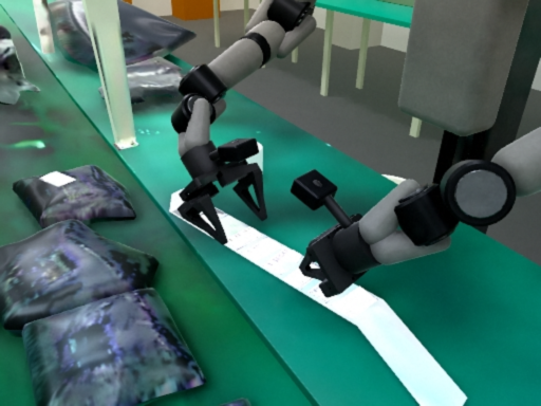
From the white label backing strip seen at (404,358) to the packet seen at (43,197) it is 60.7 cm.
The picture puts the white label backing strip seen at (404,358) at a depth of 51.7 cm.
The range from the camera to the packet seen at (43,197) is 75.9 cm.
